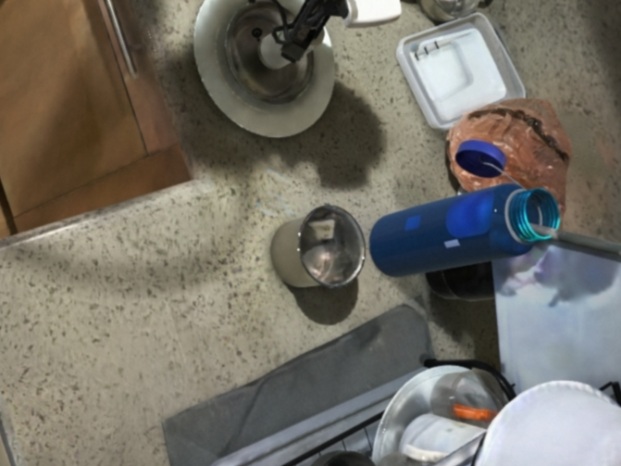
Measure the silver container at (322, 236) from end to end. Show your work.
Real size ≈ 12.3 cm
Endpoints: (270, 246), (365, 246)
Size in the image = 365 - 270 = 95 px
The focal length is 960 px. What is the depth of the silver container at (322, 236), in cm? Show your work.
Distance from the camera = focal length × real size / size in the image = 960 × 12.3 / 95 = 124.3 cm
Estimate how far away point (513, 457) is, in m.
0.961
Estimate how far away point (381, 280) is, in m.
1.352
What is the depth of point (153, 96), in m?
1.308
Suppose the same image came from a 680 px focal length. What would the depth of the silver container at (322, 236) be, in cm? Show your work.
Distance from the camera = focal length × real size / size in the image = 680 × 12.3 / 95 = 88.0 cm
